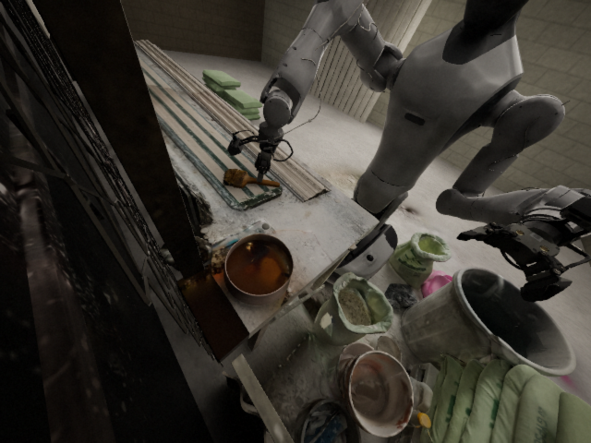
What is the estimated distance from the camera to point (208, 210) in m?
0.57

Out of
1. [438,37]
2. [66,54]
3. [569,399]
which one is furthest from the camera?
[569,399]

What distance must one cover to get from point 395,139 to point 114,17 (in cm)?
78.1

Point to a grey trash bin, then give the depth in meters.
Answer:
(533,338), 0.987 meters

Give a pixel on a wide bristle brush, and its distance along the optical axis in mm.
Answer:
(236, 174), 713 mm

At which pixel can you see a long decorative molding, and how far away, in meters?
(226, 122), 1.024 meters

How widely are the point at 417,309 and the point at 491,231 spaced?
114.4cm

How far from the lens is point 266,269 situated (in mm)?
479

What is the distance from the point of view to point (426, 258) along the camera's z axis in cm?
138.3

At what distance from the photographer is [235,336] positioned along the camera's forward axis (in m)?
0.42

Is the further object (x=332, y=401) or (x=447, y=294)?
(x=447, y=294)

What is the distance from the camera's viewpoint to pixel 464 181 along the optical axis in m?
0.64

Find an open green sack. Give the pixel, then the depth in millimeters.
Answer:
(405, 255), 1486 millimeters

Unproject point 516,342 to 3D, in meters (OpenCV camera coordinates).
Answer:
(1.213, 0.666, 1.001)

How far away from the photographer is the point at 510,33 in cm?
47.3

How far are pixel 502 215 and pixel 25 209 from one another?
111.2 centimetres

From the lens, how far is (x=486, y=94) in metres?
0.49

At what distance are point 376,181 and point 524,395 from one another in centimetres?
95.4

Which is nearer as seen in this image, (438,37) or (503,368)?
(438,37)

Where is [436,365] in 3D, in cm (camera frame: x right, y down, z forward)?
(87.7, 90.0, 113.6)

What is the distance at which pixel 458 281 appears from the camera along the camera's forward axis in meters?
0.98
